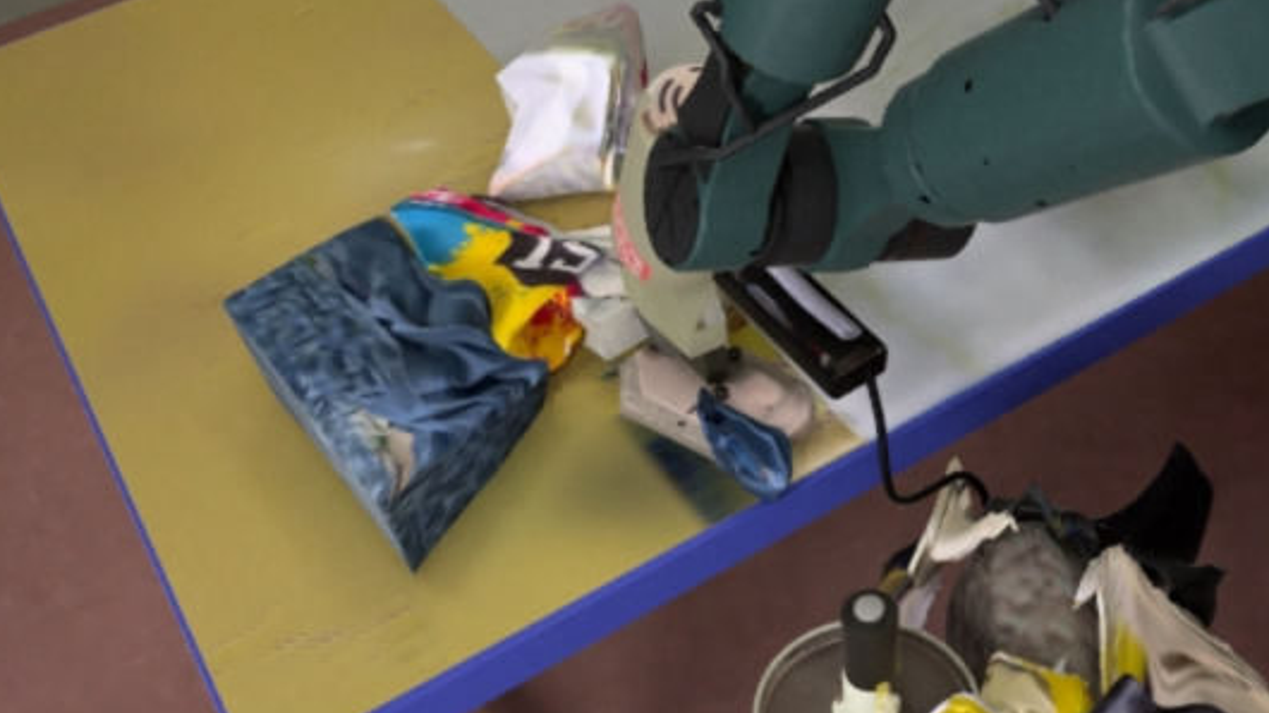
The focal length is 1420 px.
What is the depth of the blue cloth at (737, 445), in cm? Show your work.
Actual size: about 5.9 cm
Endpoints: (701, 426), (792, 475)
Apparent size = sqrt((792 - 701)^2 + (475 - 426)^2) = 103 px
Distance = focal length * actual size / apparent size = 1420 * 5.9 / 103 = 81.3 cm
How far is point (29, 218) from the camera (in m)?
1.11
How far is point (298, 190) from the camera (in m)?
1.09
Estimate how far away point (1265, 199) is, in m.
0.95
